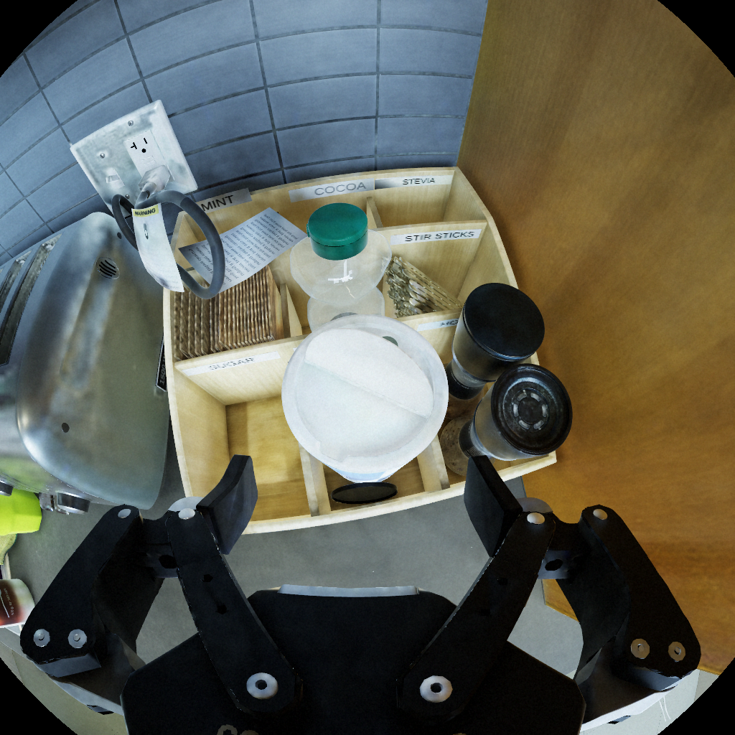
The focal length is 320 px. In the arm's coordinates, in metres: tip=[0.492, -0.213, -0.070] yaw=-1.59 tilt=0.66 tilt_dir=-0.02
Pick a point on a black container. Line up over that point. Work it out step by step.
Black container: at (509, 418)
Spot straight below the gripper: (361, 461)
Error right in the image ≈ 0.089 m
Error up in the image ≈ 0.027 m
Image right, in the arm's axes = (cos(yaw), sin(yaw)) = (cos(-1.59), sin(-1.59)) = (-0.019, -1.000)
Image up, in the arm's axes = (-sin(yaw), cos(yaw)) = (1.000, -0.019)
Move = error right × image right + error up × image up = 0.089 × (-0.019, -1.000) + 0.027 × (1.000, -0.019) = (0.025, -0.090) m
New position = tip + move = (0.492, -0.213) + (0.025, -0.090) = (0.517, -0.303) m
Distance to move = √(0.025² + (-0.090)²) = 0.093 m
Lined up already (within 0.02 m)? 0.093 ≥ 0.02, so no
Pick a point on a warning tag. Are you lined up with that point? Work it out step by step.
Warning tag: at (146, 210)
Spot straight below the gripper: (361, 461)
Error right in the image ≈ -0.146 m
Error up in the image ≈ 0.144 m
Image right, in the arm's axes = (cos(yaw), sin(yaw)) = (cos(-1.59), sin(-1.59)) = (-0.019, -1.000)
Image up, in the arm's axes = (-sin(yaw), cos(yaw)) = (1.000, -0.019)
Move = error right × image right + error up × image up = -0.146 × (-0.019, -1.000) + 0.144 × (1.000, -0.019) = (0.147, 0.143) m
New position = tip + move = (0.492, -0.213) + (0.147, 0.143) = (0.639, -0.070) m
Distance to move = √(0.147² + 0.143²) = 0.205 m
Lined up (within 0.02 m)? 0.205 ≥ 0.02, so no
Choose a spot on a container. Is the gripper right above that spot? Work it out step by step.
Container: at (354, 270)
Spot straight below the gripper: (361, 461)
Error right in the image ≈ -0.006 m
Error up in the image ≈ 0.123 m
Image right, in the arm's axes = (cos(yaw), sin(yaw)) = (cos(-1.59), sin(-1.59)) = (-0.019, -1.000)
Image up, in the arm's axes = (-sin(yaw), cos(yaw)) = (1.000, -0.019)
Move = error right × image right + error up × image up = -0.006 × (-0.019, -1.000) + 0.123 × (1.000, -0.019) = (0.123, 0.004) m
New position = tip + move = (0.492, -0.213) + (0.123, 0.004) = (0.615, -0.209) m
Distance to move = √(0.123² + 0.004²) = 0.123 m
Lined up (within 0.02 m)? 0.123 ≥ 0.02, so no
